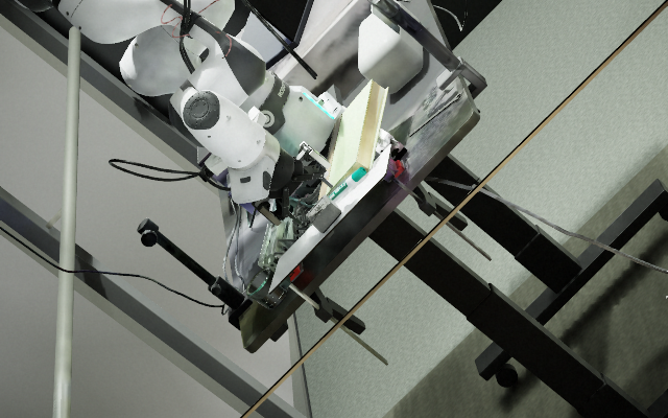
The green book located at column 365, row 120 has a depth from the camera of 14.8 feet.
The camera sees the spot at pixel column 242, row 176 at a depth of 13.8 feet.
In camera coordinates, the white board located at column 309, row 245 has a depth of 14.4 feet.
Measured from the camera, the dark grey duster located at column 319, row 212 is 14.3 feet away.
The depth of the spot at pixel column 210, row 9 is 14.9 feet.
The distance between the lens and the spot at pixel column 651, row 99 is 19.6 feet.
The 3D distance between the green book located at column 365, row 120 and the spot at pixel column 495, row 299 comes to 1.5 feet.
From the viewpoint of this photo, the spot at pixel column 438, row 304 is 20.3 feet away.
